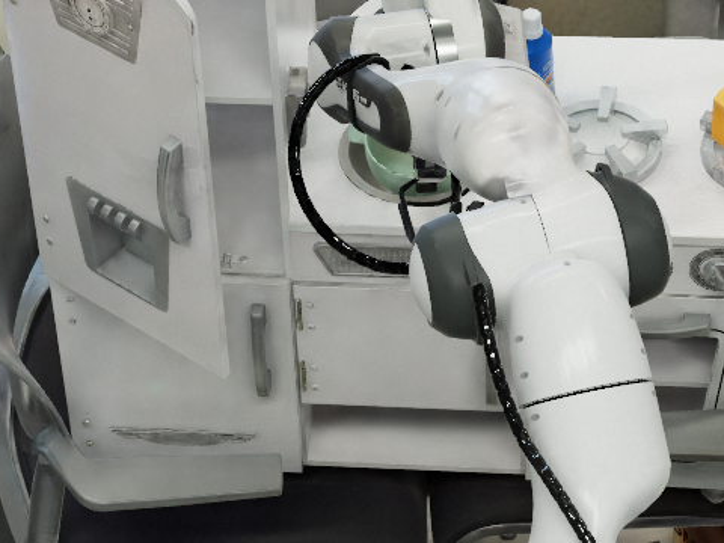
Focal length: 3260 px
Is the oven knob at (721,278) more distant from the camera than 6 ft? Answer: Yes.
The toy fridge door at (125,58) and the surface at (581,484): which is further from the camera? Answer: The toy fridge door at (125,58).
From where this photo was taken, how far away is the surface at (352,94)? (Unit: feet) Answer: Approximately 9.6 ft.
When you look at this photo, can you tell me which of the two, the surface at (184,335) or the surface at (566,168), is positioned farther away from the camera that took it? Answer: The surface at (184,335).
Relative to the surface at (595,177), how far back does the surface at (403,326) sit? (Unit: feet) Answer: Approximately 2.2 ft.
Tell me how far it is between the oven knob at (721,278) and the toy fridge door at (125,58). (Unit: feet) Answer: Approximately 2.2 ft.
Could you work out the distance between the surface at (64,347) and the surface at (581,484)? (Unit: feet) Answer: Approximately 3.4 ft.
